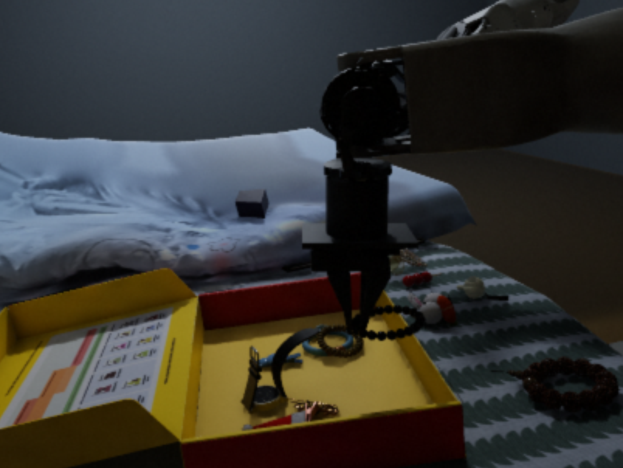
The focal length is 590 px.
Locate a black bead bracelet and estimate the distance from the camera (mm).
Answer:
(371, 337), 568 mm

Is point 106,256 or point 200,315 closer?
point 200,315

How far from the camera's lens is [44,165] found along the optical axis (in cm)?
161.2

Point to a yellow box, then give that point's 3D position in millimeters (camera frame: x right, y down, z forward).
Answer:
[158, 358], at (-181, 147, 693)

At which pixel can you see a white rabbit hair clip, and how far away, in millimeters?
[439,307], 845 millimeters

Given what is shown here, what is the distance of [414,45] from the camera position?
478mm

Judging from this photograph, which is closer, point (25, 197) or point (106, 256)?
point (106, 256)

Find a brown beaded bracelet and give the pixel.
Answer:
[530, 381]

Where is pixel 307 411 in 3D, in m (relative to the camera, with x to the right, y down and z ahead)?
(-0.005, 0.186, 0.637)

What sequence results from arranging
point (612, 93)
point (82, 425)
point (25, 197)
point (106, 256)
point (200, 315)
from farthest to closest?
point (25, 197) > point (106, 256) > point (200, 315) > point (82, 425) > point (612, 93)

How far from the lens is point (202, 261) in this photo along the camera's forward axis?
104.4 cm

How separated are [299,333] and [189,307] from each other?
0.668 feet

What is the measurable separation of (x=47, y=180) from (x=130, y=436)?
1.160 metres

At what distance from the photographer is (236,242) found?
1080 millimetres

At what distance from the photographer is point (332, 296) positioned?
2.887 feet

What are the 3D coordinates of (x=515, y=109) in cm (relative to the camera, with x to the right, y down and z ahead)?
(15.8, -9.8, 47.1)

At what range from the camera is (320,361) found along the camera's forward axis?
0.758 meters

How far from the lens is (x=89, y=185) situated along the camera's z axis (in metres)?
1.499

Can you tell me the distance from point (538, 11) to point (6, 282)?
3.597 ft

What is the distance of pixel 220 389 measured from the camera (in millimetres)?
714

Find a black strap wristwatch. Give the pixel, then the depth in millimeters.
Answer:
(253, 395), 659 millimeters

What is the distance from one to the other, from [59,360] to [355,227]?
0.451 meters
